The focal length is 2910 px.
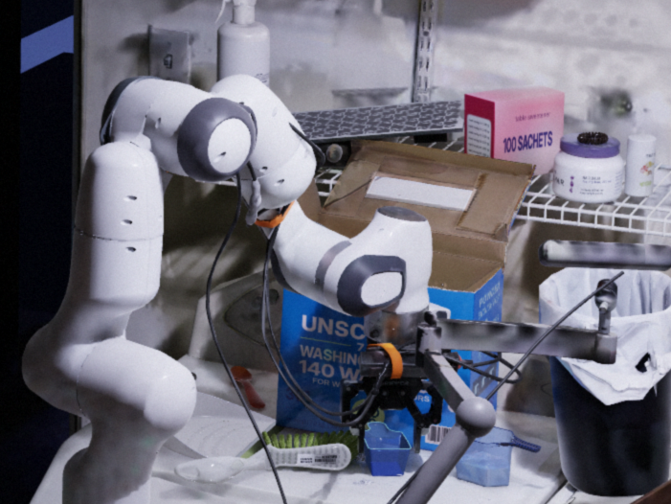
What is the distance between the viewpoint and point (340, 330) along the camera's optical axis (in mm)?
4140

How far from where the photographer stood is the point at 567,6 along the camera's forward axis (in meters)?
4.504

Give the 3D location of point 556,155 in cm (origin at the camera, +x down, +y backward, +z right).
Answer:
(-14.2, -429.6, 32.6)

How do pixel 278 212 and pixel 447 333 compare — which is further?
pixel 278 212

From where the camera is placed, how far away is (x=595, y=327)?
3861 millimetres

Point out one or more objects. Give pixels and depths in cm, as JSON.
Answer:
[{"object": "small white bottle", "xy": [637, 149], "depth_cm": 429.1}, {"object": "white jar", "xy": [572, 171], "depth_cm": 425.6}, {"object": "blue scoop", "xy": [387, 457], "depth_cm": 402.9}]

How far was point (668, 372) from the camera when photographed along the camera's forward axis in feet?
12.895

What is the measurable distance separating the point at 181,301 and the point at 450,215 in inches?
29.78

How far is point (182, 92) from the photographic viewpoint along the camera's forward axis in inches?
141.10

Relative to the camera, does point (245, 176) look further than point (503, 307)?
No

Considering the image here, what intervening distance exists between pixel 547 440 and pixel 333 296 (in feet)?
1.709

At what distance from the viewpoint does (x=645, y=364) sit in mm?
3852

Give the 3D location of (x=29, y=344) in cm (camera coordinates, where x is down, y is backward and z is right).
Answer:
(11.6, -367.4, -38.6)

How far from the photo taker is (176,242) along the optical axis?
190.22 inches

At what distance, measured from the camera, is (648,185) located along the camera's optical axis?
4308 mm

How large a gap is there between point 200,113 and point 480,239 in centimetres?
77.2

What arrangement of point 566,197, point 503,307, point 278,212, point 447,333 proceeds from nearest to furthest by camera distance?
point 447,333, point 278,212, point 566,197, point 503,307

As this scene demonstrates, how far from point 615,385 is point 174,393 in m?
0.647
